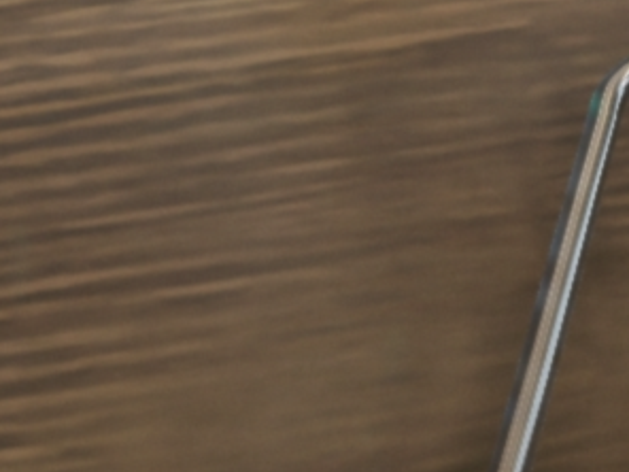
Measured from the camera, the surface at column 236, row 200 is 23.2 centimeters away.
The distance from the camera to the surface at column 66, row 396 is 21.0 centimeters.
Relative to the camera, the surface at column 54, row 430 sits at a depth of 20.7 centimeters.
